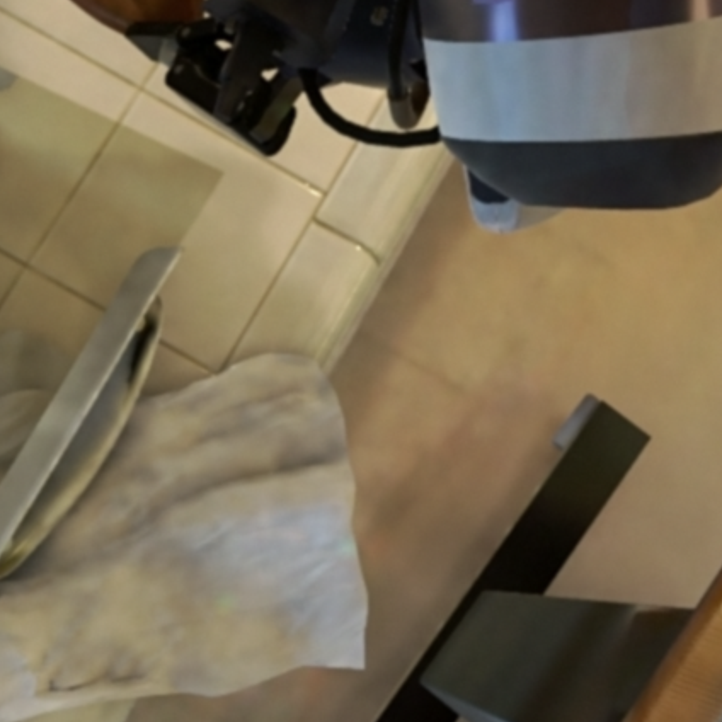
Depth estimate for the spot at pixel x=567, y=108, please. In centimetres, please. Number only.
35.2
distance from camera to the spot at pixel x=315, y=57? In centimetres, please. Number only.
45.1
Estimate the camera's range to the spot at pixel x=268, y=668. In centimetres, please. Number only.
70.0
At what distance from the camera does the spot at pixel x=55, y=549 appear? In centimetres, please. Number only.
67.2
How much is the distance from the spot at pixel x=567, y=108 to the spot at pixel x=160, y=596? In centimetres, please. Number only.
39.2
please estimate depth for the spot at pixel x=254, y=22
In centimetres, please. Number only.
44.0
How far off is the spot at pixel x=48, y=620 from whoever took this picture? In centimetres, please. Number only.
65.8
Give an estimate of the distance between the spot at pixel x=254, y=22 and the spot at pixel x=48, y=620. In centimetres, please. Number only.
32.9
